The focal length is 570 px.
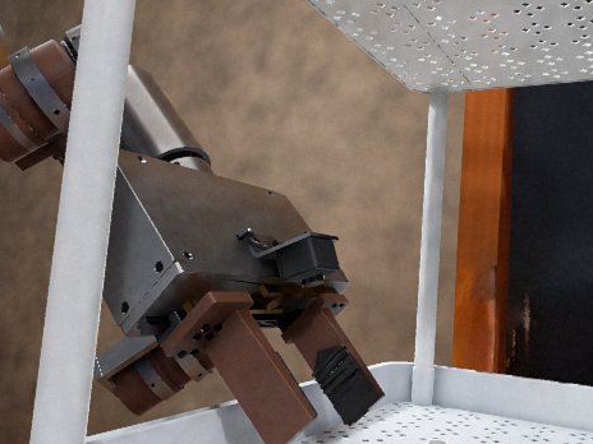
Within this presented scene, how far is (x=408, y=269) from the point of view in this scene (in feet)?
5.497

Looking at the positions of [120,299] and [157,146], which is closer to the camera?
[120,299]

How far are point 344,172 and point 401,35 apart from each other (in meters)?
1.421

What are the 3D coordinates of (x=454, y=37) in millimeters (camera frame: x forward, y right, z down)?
(385, 109, -128)

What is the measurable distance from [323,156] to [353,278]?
40.9 cm

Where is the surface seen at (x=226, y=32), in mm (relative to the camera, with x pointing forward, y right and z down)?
(2089, -246, -681)

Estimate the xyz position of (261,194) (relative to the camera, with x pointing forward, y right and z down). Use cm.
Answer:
(37.4, -2.2, -1.8)

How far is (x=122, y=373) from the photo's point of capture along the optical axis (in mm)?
591

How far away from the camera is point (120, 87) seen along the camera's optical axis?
0.668 feet

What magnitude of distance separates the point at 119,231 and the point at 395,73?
28.2 centimetres

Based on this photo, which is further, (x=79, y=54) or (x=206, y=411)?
(x=206, y=411)

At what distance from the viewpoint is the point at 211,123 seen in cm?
207.4

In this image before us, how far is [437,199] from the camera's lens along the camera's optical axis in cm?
48.0

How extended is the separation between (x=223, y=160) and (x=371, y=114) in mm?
560

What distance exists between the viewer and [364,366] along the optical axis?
310mm

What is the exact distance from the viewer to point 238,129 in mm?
2017

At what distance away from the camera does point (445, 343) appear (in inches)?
62.98

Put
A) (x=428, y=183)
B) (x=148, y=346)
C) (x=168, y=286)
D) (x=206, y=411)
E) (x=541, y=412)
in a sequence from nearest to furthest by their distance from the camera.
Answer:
(x=168, y=286) → (x=206, y=411) → (x=541, y=412) → (x=428, y=183) → (x=148, y=346)

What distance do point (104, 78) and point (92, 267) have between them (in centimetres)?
6.3

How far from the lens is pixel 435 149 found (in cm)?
48.4

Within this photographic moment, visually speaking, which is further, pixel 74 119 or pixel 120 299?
pixel 120 299

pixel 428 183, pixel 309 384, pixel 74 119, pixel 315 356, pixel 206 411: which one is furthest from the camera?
pixel 428 183

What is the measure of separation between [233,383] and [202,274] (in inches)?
2.07
